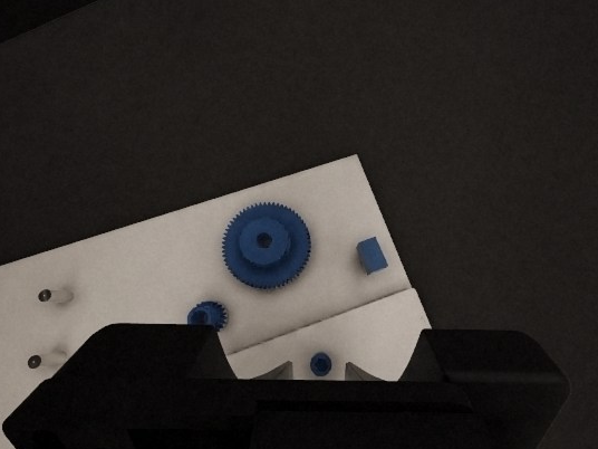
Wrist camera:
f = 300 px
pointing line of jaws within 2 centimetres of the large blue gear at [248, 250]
No.
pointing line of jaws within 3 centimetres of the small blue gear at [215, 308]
No.
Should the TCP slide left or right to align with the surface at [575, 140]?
Right.
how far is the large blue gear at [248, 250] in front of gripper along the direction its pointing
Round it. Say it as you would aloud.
Seven centimetres.
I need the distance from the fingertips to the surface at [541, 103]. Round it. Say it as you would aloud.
Twenty-nine centimetres.
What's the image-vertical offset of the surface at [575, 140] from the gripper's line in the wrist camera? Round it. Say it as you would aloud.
Up: nine centimetres.
